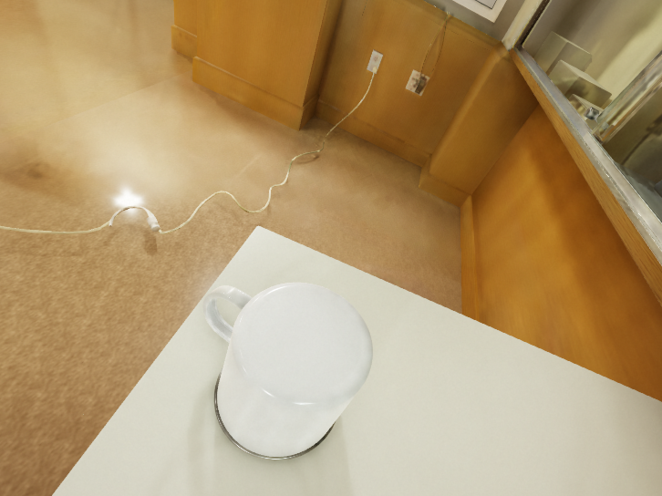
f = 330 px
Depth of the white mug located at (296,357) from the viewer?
17.8 centimeters
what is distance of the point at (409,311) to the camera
35.1 centimeters
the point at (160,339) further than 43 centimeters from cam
Yes
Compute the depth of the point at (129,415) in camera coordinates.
21.1 centimeters
